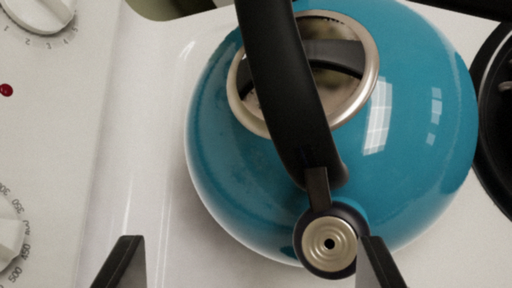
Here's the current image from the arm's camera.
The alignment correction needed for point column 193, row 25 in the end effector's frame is 0.062 m to the left and 0.057 m up.
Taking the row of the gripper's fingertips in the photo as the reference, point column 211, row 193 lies above it.
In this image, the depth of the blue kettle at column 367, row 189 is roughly 0.292 m.
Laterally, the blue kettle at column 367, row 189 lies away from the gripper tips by 0.064 m to the right.
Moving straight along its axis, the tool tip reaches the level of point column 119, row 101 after 0.351 m.
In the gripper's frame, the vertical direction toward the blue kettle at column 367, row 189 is down.
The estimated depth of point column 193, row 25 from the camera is 0.542 m.
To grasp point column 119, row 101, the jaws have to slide left.
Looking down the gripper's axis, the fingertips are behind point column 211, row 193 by 0.176 m.
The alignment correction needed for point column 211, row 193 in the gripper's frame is 0.027 m to the left and 0.042 m down.
